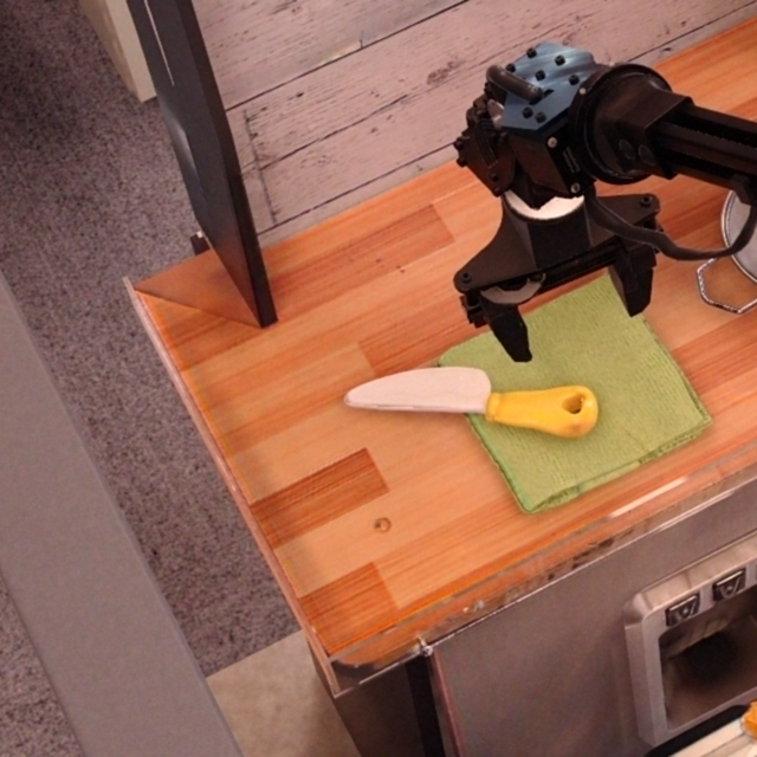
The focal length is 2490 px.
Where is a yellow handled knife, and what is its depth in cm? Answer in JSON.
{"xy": [424, 389], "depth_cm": 126.5}
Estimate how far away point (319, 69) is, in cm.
124.2
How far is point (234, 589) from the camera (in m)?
1.850
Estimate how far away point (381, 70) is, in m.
1.265
